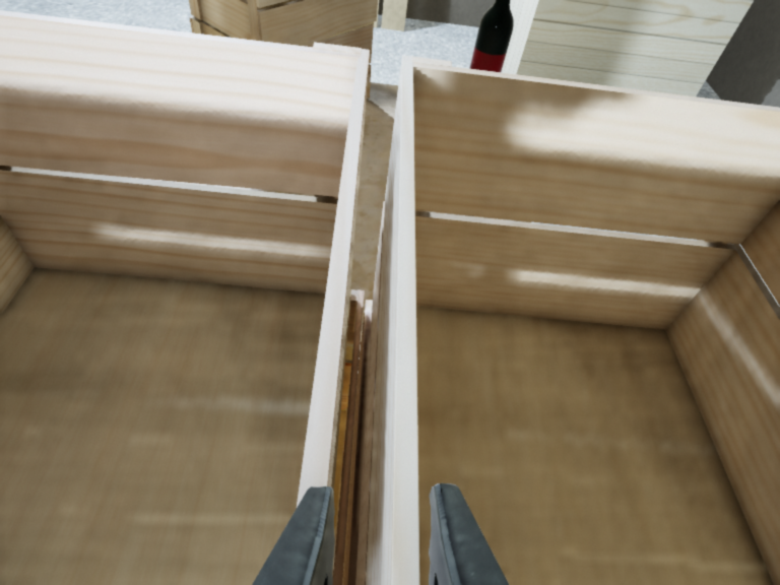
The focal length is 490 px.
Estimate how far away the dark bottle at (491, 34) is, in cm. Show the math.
Physical size: about 7.2 cm
Endpoints: (478, 31), (510, 39)
Size in the image = sqrt((510 - 478)^2 + (39 - 31)^2) = 33 px
Depth = focal length * physical size / size in the image = 490 * 7.2 / 33 = 106.9 cm
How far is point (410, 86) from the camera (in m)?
0.283
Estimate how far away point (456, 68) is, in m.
0.306
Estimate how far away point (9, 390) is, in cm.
37.3
